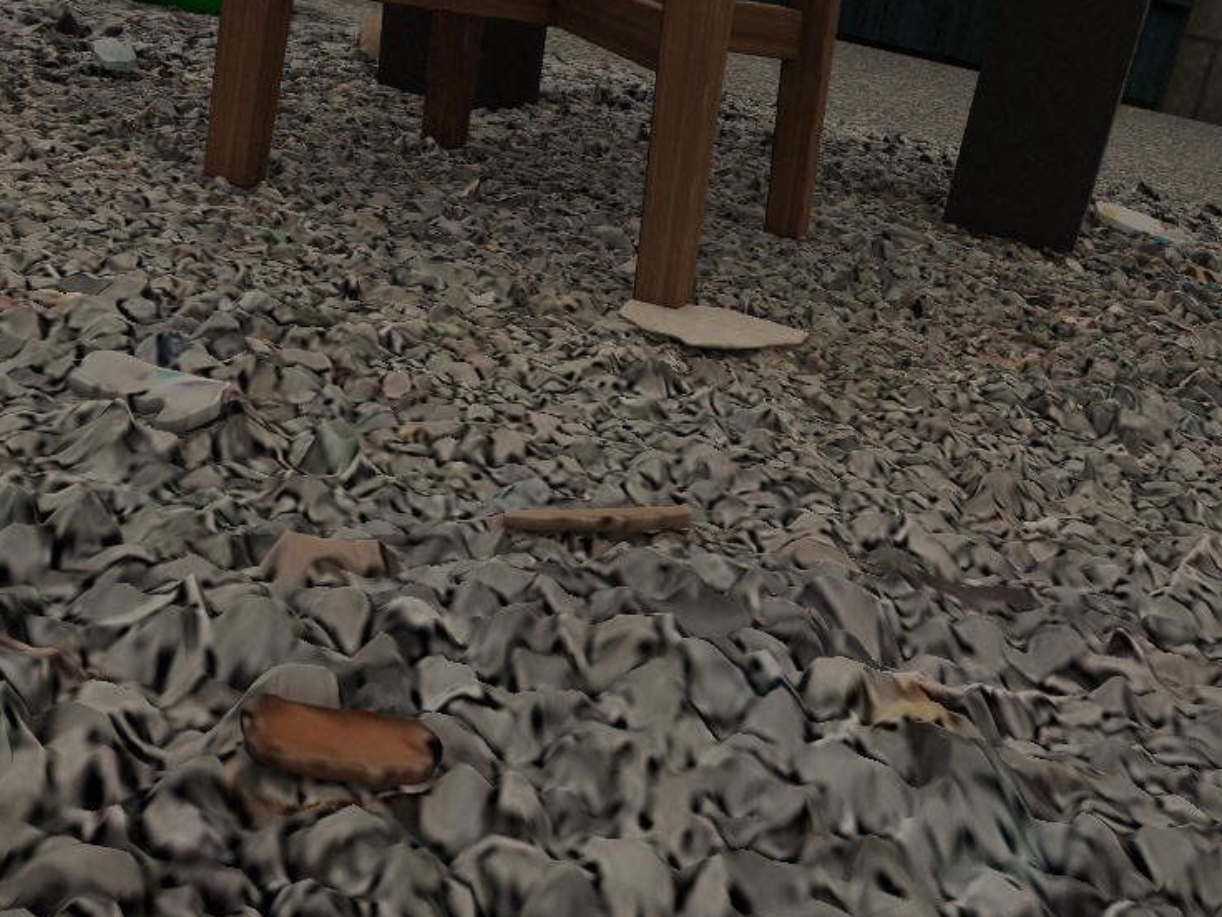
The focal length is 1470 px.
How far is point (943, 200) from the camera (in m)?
1.663
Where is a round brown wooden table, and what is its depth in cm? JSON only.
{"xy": [686, 102], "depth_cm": 99.0}
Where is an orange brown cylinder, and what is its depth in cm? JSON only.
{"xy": [271, 736], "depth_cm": 44.6}
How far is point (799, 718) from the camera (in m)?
0.524
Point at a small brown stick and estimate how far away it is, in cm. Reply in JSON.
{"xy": [550, 522], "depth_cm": 66.2}
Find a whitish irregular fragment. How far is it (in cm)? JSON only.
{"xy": [188, 407], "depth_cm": 68.2}
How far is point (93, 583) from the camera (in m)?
0.537
